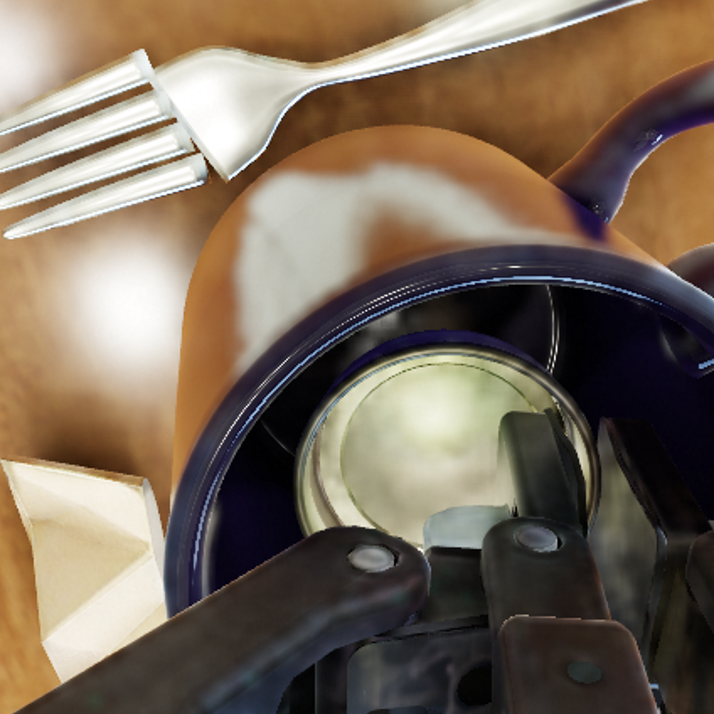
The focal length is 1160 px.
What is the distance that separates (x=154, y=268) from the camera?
8.72 inches

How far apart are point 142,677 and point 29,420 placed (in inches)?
5.47

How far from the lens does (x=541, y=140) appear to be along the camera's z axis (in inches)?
8.71

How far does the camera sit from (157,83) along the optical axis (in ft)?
0.683

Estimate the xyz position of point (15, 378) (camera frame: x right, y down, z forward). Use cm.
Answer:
(-6.5, 0.4, 22.6)

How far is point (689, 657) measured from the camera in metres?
0.128

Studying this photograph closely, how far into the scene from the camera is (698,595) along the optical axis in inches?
4.83

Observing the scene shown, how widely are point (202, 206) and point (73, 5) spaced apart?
0.135ft

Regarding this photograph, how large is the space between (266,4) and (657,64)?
0.074 meters

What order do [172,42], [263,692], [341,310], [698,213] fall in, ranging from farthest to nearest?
[698,213] → [172,42] → [341,310] → [263,692]

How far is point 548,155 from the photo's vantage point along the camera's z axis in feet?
0.730

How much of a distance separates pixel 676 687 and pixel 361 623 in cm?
4.2

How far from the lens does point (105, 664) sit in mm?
100

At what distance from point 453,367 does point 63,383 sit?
3.64 inches

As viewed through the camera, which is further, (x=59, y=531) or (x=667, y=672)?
(x=59, y=531)

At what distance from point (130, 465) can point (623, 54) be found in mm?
125

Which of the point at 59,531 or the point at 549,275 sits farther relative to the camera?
the point at 59,531

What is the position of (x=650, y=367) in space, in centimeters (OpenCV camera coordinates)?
(4.8, 0.2, 18.8)

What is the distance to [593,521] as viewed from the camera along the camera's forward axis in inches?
6.45

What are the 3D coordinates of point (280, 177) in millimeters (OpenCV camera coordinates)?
(-13, -31, 199)

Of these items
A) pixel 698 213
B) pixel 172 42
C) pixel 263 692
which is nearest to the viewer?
pixel 263 692

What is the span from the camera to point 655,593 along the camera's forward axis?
0.441 feet

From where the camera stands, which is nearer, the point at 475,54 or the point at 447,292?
the point at 447,292
